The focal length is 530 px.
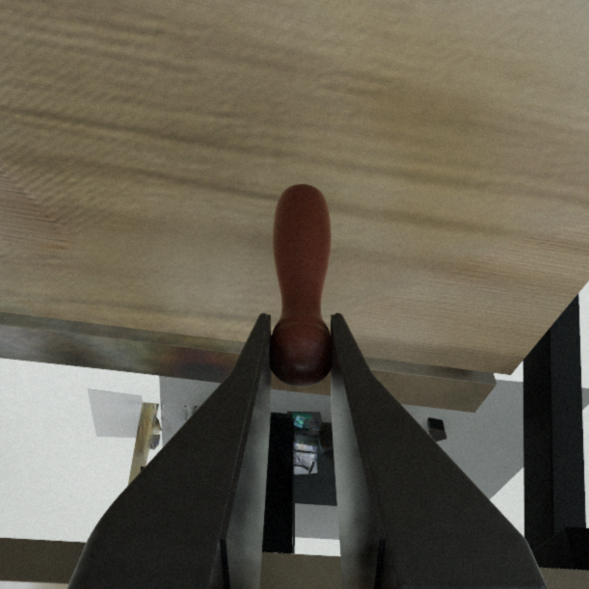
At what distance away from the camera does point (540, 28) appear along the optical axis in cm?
17.7

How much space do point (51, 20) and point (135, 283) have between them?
124mm

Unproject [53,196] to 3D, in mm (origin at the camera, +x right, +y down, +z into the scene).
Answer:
(-103, -42, 227)

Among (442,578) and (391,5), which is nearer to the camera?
(442,578)

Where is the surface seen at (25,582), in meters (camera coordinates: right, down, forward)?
(-0.091, 0.098, 0.179)

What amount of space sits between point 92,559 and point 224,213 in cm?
17.4

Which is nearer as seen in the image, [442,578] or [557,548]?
[442,578]

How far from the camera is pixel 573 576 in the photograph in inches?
8.26

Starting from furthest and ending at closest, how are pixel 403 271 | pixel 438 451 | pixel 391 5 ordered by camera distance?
pixel 403 271 > pixel 391 5 > pixel 438 451

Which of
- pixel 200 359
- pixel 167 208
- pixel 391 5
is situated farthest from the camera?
pixel 200 359

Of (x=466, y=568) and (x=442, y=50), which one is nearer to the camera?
(x=466, y=568)

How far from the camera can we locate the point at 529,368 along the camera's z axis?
0.32 metres

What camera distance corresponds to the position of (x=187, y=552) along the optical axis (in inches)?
2.97

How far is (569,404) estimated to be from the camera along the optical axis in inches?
11.61

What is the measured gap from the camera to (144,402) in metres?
1.67

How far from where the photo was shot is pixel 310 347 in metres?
0.13

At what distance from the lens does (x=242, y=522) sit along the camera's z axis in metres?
0.09

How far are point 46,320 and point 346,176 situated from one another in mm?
190

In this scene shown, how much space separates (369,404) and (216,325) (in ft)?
0.63

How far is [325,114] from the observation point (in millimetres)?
199

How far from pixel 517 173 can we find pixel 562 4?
6.4cm

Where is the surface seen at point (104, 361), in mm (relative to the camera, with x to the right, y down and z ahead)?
(-113, 40, 313)

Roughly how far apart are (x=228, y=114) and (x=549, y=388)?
230mm
